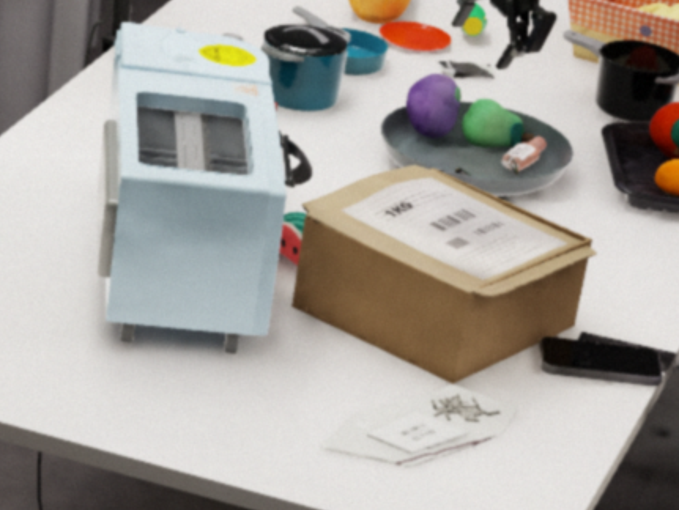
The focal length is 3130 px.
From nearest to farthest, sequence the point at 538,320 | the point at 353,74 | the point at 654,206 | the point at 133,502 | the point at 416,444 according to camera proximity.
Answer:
the point at 416,444, the point at 538,320, the point at 654,206, the point at 353,74, the point at 133,502

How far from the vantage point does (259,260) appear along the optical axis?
3.416 m

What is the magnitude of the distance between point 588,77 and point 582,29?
3.07 inches

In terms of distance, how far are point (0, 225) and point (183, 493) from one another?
1113mm

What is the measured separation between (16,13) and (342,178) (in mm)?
1716

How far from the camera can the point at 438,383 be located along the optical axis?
347.3cm

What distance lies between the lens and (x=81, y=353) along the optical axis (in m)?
3.434

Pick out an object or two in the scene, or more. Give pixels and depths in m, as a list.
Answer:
- purple fruit (426, 98): 4.061 m
- black saucepan (624, 81): 4.214 m
- black phone (580, 365): 3.528 m
- brown cardboard box (446, 303): 3.451 m

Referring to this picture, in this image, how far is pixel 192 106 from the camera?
3599mm

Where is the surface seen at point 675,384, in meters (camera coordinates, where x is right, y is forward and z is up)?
(0.566, 5.269, -0.219)

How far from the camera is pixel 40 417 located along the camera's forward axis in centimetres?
329.0

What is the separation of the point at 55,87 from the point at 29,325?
246.8cm

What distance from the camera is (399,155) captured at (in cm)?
396.4

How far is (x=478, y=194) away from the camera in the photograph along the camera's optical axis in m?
3.679

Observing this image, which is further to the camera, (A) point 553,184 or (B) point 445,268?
(A) point 553,184

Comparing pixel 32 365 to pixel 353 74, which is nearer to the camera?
pixel 32 365

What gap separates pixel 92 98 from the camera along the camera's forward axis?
4.094 meters

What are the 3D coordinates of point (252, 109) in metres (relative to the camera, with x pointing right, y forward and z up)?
(-0.099, 3.584, 0.167)
